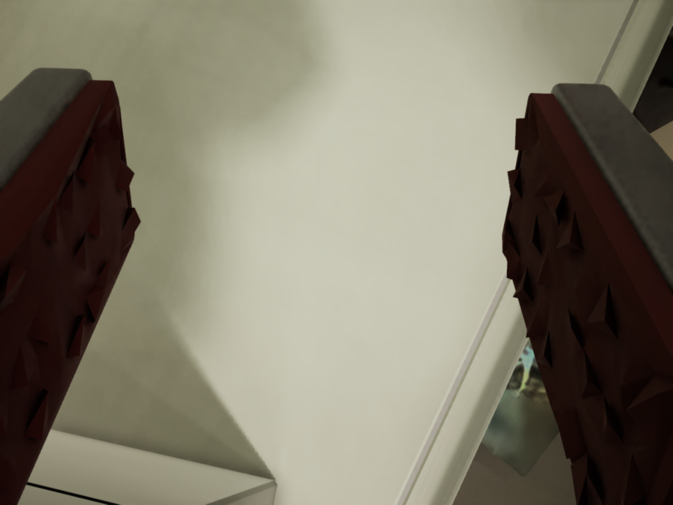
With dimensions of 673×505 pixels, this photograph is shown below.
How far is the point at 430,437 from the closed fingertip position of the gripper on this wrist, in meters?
0.198

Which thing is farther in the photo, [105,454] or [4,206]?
[105,454]

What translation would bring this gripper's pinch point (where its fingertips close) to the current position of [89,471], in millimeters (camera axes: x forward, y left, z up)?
(129, 64, -66)

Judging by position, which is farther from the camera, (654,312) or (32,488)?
(32,488)

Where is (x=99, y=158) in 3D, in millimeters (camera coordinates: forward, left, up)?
(64, 20, 8)

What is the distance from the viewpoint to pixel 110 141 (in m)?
0.065

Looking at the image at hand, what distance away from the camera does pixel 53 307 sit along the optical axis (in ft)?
0.177

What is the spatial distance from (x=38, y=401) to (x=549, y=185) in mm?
41

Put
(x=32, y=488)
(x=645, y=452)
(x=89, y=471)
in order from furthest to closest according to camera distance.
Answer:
(x=89, y=471) → (x=32, y=488) → (x=645, y=452)

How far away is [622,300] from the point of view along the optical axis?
0.044 metres

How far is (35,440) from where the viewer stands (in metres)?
0.052

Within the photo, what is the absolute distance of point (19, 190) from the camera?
51 mm

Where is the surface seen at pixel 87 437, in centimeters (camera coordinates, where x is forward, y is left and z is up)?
(27.1, 8.8, -6.5)

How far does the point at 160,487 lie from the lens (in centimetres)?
20.0

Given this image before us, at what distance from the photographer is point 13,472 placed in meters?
0.048

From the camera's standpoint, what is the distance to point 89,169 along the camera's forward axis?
0.198 ft

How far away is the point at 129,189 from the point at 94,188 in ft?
0.039

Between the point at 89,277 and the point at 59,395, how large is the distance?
0.035 feet

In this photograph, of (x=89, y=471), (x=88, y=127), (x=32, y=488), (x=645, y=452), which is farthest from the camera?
(x=89, y=471)

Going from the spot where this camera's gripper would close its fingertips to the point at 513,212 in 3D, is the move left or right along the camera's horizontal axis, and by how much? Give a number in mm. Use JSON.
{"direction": "right", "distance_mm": 18}

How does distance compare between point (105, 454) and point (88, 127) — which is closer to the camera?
point (88, 127)

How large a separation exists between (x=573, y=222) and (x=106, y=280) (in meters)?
0.039

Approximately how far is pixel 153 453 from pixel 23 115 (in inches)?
8.81

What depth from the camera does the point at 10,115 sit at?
0.197ft

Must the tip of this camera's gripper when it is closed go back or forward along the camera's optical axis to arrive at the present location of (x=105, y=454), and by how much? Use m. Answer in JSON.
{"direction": "forward", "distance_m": 0.165}

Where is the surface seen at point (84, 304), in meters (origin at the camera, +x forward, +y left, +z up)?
(0.062, 0.020, -0.004)
